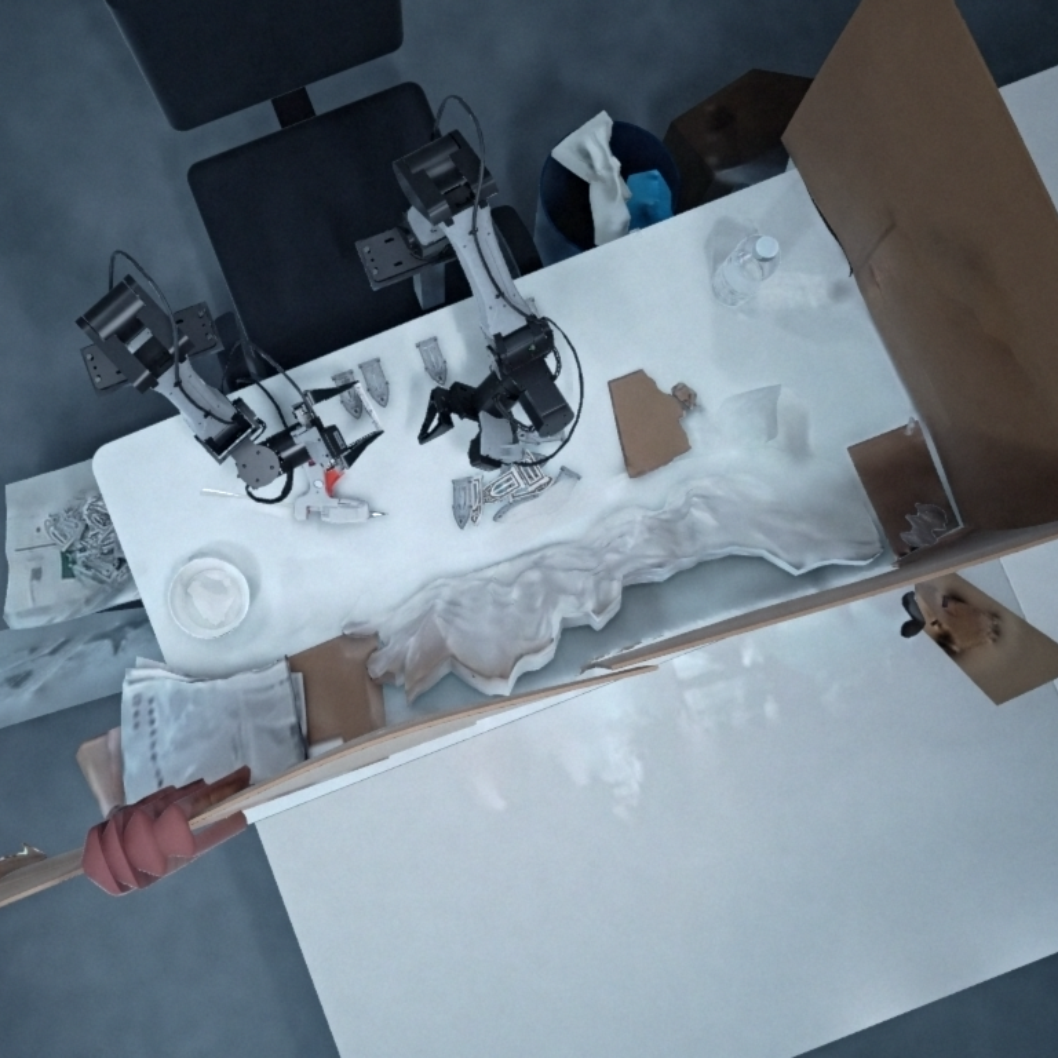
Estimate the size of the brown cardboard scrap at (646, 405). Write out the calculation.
Physical size ≈ 15.4 cm
Endpoints: (638, 370), (661, 466)
Apparent size = √((661 - 638)² + (466 - 370)²) = 99 px
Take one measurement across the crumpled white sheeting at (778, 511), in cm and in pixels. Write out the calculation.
Physical size ≈ 29.7 cm
Endpoints: (675, 524), (862, 501)
Apparent size = √((862 - 675)² + (524 - 501)²) = 188 px
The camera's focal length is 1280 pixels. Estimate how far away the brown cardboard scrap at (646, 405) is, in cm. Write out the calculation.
Depth = focal length · physical size / apparent size = 1280 · 15.4 / 99 = 199.1 cm
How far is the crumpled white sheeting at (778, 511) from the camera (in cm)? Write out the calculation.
Depth = focal length · physical size / apparent size = 1280 · 29.7 / 188 = 202.2 cm
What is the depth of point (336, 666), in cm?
194.1
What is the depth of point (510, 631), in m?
1.852
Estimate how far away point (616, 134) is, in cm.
232.8
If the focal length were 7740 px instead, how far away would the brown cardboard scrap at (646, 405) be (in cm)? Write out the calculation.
Depth = focal length · physical size / apparent size = 7740 · 15.4 / 99 = 1204.0 cm
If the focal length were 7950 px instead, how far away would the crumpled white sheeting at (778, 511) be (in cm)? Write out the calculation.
Depth = focal length · physical size / apparent size = 7950 · 29.7 / 188 = 1255.9 cm
